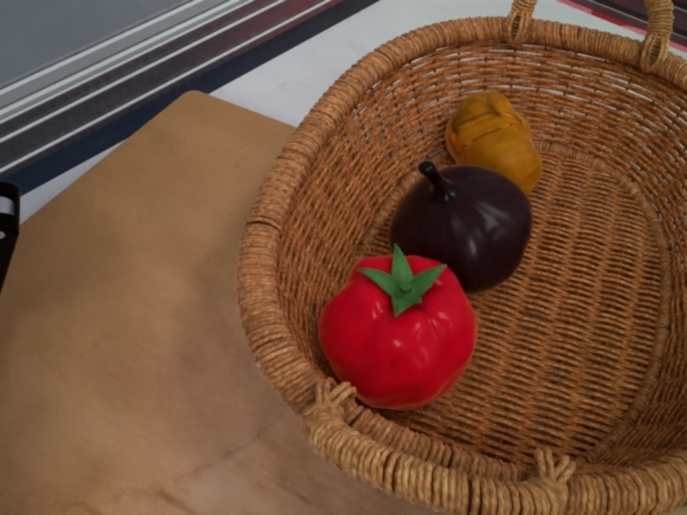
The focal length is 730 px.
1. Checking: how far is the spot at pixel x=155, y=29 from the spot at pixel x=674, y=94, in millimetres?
533
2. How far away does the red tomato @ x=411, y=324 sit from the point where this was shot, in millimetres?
352
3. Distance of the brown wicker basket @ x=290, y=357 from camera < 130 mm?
No
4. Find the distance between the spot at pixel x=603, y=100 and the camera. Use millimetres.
528
